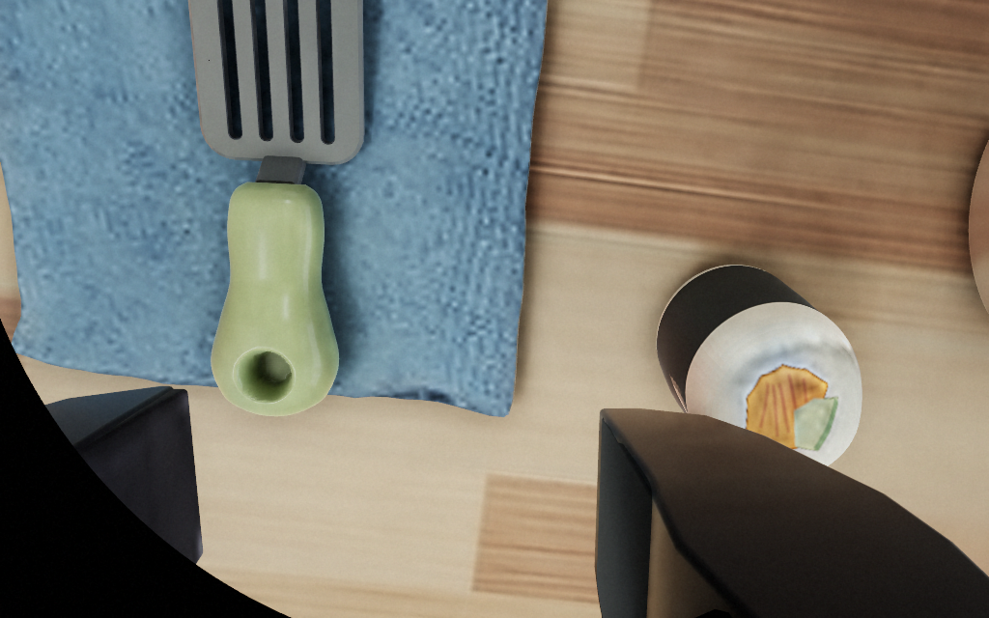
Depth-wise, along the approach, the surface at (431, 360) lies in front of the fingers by 7.2 cm.
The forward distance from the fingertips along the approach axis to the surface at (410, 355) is 7.2 cm.
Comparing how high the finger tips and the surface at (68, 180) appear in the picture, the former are lower.
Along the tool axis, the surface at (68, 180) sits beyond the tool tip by 7.1 cm.
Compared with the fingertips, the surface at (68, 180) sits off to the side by 7.5 cm left.
